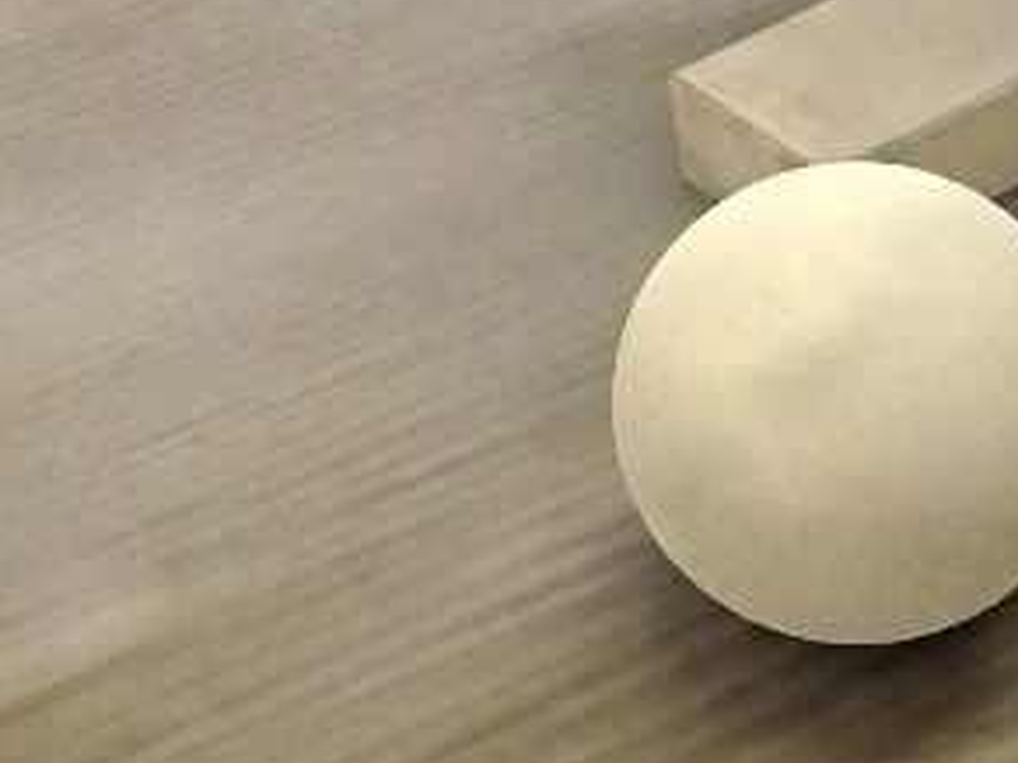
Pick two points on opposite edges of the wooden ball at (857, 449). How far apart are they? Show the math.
Actual size ≈ 4.0 cm
Edges: (857, 161), (857, 643)
Size in the image = 643 - 161 = 482 px
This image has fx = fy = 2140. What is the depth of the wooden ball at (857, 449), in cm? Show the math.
Depth = focal length * actual size / size in the image = 2140 * 4.0 / 482 = 17.8 cm
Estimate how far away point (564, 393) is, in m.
0.226
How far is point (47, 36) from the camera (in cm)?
30.8
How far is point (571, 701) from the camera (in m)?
0.191
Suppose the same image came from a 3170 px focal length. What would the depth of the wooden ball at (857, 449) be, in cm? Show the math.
Depth = focal length * actual size / size in the image = 3170 * 4.0 / 482 = 26.3 cm
